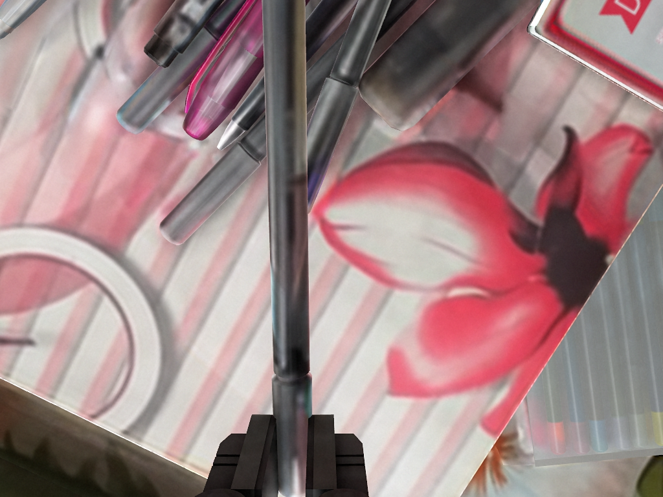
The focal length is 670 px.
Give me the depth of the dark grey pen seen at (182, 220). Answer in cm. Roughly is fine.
Roughly 21 centimetres from the viewpoint.

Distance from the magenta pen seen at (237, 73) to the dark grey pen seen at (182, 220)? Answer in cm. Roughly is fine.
Around 5 centimetres.

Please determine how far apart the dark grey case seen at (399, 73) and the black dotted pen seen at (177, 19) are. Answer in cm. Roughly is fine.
I get 7 centimetres.

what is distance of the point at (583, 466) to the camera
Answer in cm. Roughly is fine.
Estimated at 44 centimetres.

